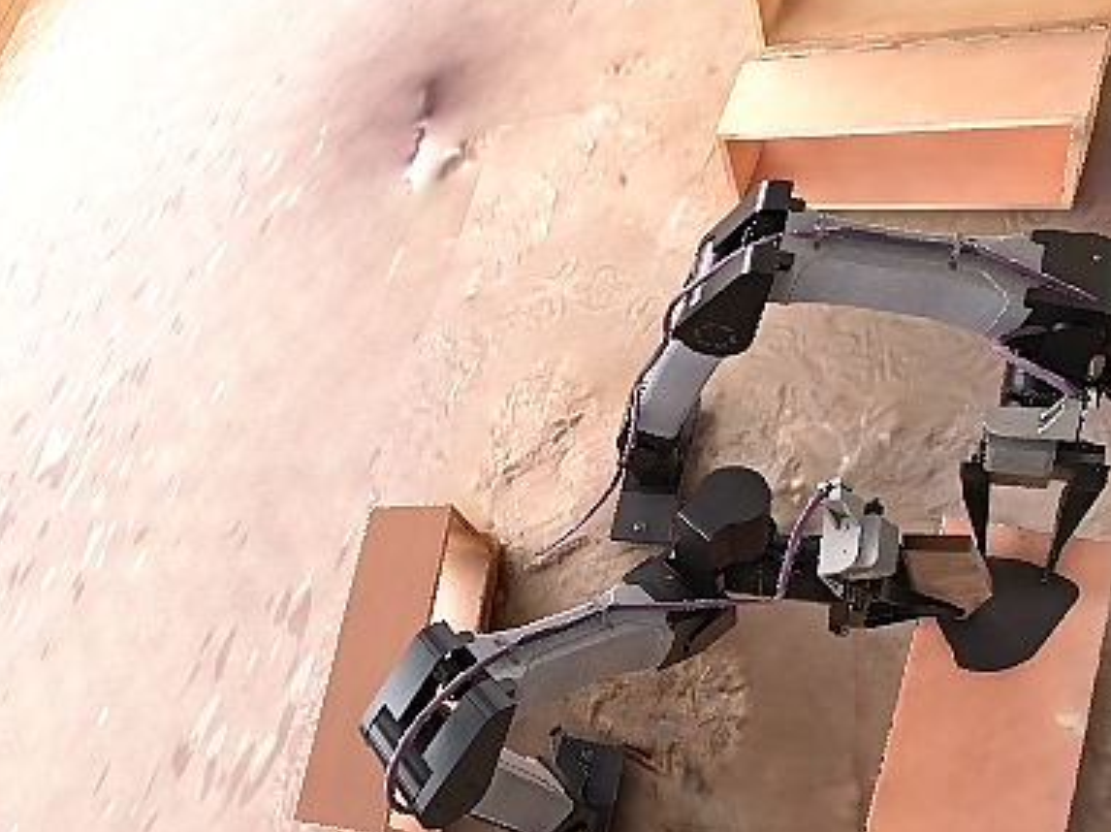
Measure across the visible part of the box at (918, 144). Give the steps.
Actual size ≈ 18.9 cm
Opposite edges: (909, 46), (925, 209)
Size in the image = sqrt((925 - 909)^2 + (209 - 46)^2) = 164 px
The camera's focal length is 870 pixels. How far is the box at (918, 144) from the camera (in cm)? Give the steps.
Distance from the camera = focal length * actual size / size in the image = 870 * 18.9 / 164 = 100.3 cm
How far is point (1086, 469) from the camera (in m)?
0.643
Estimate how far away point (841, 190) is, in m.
1.156
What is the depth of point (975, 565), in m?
0.641
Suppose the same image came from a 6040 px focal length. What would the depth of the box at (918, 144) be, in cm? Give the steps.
Distance from the camera = focal length * actual size / size in the image = 6040 * 18.9 / 164 = 696.1 cm
